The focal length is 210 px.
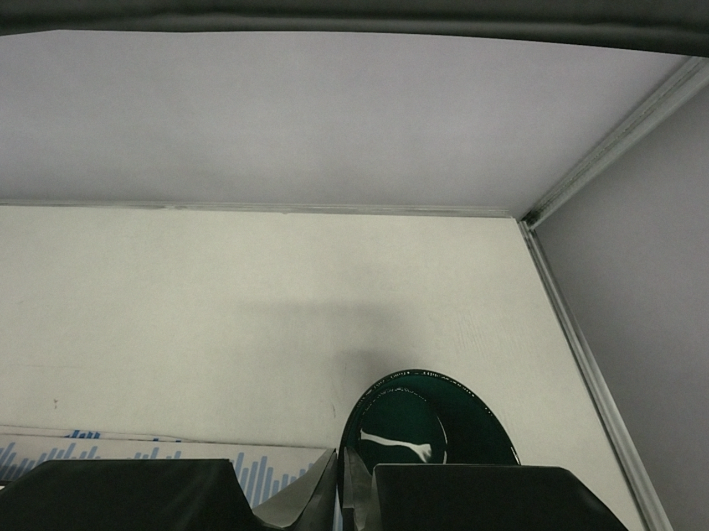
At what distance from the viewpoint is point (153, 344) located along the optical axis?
0.894 feet

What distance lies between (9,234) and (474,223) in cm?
79.5

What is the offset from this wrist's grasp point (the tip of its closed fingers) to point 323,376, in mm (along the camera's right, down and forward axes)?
(-30, 44, 147)

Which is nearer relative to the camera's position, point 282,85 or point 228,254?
point 282,85

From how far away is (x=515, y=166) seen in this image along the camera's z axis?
1.103 feet

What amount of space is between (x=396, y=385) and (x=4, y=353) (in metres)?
0.492

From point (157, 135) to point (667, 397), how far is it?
0.731 meters

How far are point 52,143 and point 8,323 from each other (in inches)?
10.92

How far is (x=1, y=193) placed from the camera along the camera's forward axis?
43.8 centimetres

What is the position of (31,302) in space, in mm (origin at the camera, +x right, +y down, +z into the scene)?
(-461, 53, 301)

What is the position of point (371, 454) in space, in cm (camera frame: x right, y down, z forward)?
(1.3, 14.7, 16.4)

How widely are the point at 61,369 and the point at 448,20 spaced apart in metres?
0.466

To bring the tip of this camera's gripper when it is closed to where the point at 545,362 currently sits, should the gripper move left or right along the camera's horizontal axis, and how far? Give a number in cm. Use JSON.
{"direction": "right", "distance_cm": 23.9}

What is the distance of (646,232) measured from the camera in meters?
0.254

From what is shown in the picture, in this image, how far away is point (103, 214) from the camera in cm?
37.9

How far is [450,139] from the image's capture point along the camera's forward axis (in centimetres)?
30.3

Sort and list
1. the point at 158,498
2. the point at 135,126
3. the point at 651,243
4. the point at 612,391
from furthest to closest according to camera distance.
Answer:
the point at 135,126 > the point at 612,391 > the point at 651,243 > the point at 158,498

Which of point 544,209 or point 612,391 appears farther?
point 544,209

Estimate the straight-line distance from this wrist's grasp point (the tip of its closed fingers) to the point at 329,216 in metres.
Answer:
0.319

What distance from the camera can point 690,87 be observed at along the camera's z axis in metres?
0.212

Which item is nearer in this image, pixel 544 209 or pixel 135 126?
pixel 135 126

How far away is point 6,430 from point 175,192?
0.375 m

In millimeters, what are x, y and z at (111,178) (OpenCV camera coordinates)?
(-453, -161, 393)

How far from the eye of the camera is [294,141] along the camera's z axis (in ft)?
1.036

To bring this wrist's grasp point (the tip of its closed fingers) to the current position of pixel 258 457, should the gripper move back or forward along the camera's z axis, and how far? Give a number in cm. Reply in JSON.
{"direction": "forward", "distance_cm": 11.0}

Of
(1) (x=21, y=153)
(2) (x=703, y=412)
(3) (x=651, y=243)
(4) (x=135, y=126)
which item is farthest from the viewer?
(1) (x=21, y=153)

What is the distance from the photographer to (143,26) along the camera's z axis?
0.040ft
